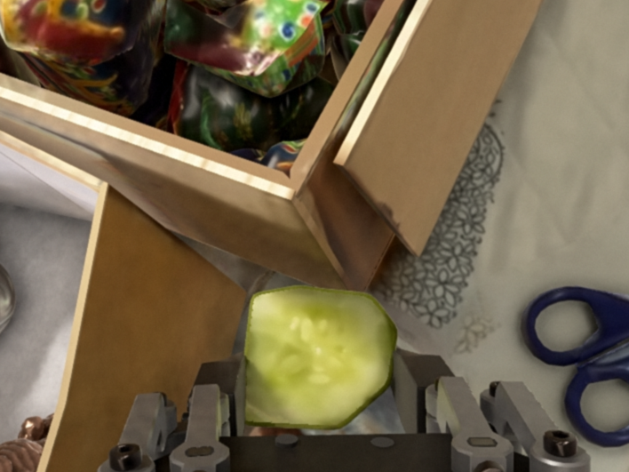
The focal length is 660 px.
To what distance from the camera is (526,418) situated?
0.134 metres

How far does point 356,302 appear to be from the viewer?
22.1 centimetres

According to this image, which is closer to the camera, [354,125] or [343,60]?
[354,125]

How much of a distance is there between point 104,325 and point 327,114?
94mm

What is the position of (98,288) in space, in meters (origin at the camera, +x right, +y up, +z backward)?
(-0.066, -0.016, -0.198)

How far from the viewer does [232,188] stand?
0.190 meters

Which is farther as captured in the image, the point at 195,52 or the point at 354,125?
the point at 195,52

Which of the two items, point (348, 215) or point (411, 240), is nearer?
point (348, 215)

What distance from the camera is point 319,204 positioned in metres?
0.199

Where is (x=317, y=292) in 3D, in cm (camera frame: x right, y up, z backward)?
(0.1, -1.9, -22.4)

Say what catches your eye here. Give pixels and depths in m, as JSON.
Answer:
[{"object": "cut green cucumber", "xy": [321, 361], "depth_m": 0.213}, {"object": "blue handled scissors", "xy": [622, 316], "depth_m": 0.291}]

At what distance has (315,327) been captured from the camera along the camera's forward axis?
218 mm

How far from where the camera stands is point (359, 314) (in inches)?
8.65

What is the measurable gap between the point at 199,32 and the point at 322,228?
11.7 centimetres

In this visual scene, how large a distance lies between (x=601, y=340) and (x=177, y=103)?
0.690ft

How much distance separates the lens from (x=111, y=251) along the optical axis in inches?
8.06

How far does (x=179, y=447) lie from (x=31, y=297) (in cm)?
24.9

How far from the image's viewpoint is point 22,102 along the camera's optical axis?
20.0 cm
